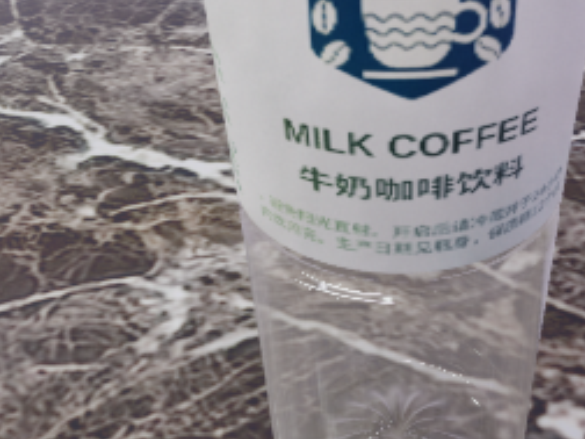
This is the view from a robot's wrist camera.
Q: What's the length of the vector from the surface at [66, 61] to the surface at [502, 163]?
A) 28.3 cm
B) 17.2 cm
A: A
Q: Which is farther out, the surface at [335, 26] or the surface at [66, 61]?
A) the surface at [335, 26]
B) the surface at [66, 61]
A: B
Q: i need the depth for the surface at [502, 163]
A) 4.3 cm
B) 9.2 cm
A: B
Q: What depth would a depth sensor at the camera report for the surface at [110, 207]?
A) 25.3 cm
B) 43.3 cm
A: A
